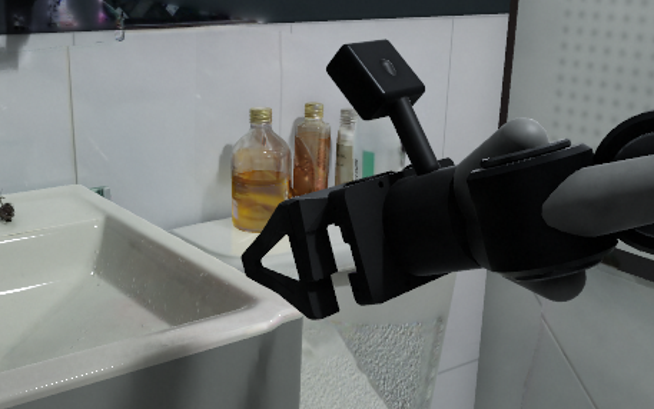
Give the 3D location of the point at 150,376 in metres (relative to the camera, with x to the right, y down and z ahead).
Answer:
(-0.119, 0.116, 0.588)

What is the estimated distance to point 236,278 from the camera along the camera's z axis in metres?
0.713

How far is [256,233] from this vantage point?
1.079m

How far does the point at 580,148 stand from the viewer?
395mm

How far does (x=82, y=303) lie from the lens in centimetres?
79.5

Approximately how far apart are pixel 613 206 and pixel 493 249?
0.058 m

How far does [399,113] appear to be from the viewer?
1.597 feet

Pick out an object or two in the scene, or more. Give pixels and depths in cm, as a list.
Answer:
- amber liquid bottle [251, 198]: 106.4 cm

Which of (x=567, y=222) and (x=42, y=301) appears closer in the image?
(x=567, y=222)

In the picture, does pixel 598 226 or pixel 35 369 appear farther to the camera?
pixel 35 369

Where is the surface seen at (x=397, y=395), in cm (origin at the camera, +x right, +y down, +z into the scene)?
(9.5, 26.2, 122.2)

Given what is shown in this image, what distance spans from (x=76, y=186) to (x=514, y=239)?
661mm

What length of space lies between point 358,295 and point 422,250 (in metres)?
0.042

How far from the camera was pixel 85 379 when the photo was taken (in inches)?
21.84

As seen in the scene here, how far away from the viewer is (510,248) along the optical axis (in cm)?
39.6

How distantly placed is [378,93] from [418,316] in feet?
2.507

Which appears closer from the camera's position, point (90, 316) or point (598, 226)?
point (598, 226)

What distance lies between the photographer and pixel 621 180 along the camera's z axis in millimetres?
373
